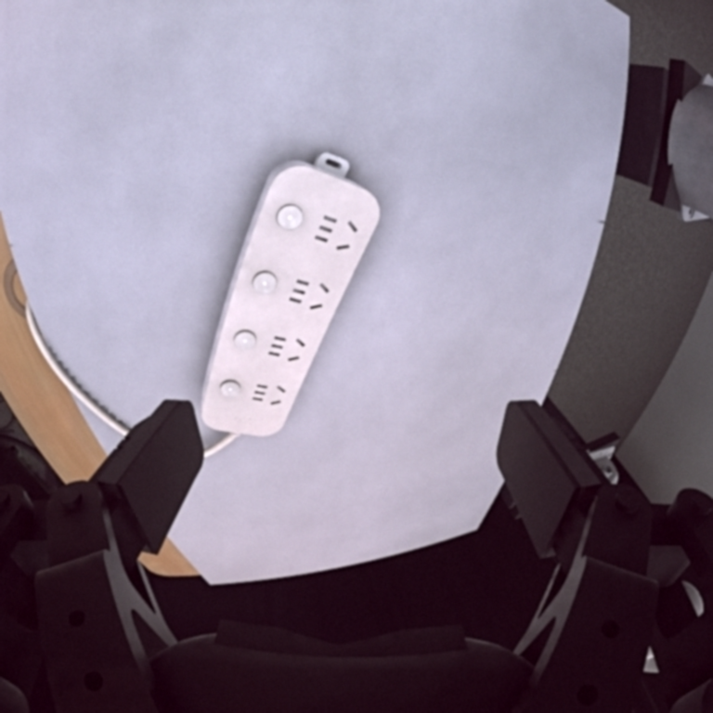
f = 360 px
**Can you tell how far pixel column 7, row 406 is from the camera? Report lengths in cm.**
92.1

**What's the camera's distance to the white power strip at column 293, row 257? Report lengths in cm.**
20.2

**Please estimate how far pixel column 404, row 181 lies from the white power cord at column 97, row 409. Report lengths in cm.**
30.7

**Is pixel column 404, row 181 nearer to the camera than the white power cord at column 97, row 409, or the other way round?**
pixel column 404, row 181

